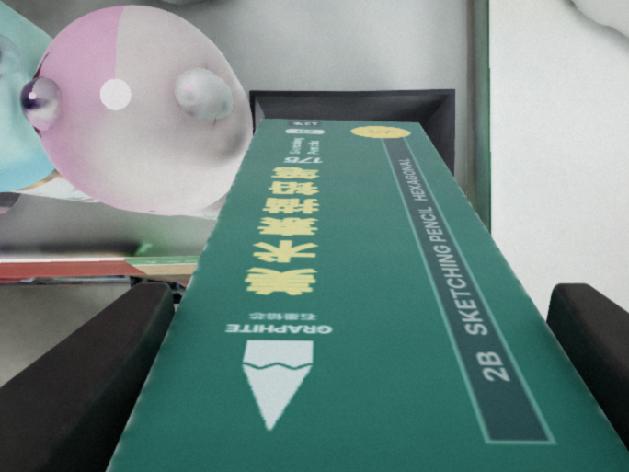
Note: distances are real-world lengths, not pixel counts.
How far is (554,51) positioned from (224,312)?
0.832 ft

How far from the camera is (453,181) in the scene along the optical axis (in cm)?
16.4

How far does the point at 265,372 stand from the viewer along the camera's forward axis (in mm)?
83

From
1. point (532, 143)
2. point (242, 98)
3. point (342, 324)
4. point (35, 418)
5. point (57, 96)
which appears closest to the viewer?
point (35, 418)

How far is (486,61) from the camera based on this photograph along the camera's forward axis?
12.32 inches

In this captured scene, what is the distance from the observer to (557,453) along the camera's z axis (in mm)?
69

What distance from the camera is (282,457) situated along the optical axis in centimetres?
6.8

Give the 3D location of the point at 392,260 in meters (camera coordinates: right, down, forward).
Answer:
(0.012, 0.004, 0.117)

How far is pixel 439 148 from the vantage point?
11.09 inches

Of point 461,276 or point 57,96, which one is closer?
point 461,276

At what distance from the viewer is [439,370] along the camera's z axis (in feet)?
0.276

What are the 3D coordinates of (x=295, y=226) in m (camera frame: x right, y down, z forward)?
(-0.003, -0.002, 0.133)

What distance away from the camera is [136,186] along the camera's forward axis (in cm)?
20.5

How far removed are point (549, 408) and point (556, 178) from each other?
9.87 inches

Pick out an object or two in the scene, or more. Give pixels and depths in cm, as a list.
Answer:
- price tag [145,266]: 37.4 cm

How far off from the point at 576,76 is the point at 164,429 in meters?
0.280

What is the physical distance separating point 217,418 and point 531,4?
10.96 inches

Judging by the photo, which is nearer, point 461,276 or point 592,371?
point 592,371
